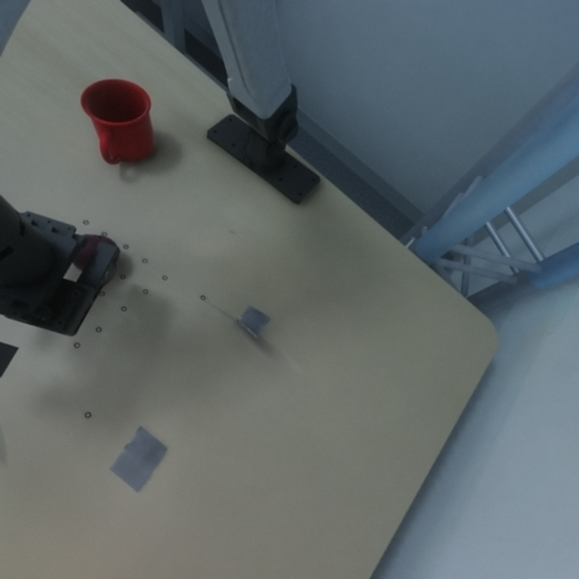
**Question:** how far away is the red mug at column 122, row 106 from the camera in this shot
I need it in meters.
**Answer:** 0.500 meters

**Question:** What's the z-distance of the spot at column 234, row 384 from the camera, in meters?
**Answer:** 0.419 meters

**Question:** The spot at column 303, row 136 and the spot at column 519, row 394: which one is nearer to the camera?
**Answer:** the spot at column 519, row 394

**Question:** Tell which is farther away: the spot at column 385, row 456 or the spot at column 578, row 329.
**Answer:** the spot at column 578, row 329

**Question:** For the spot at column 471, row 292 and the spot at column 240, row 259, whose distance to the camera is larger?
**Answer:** the spot at column 471, row 292

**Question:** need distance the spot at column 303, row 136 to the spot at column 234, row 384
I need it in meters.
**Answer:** 1.498 meters

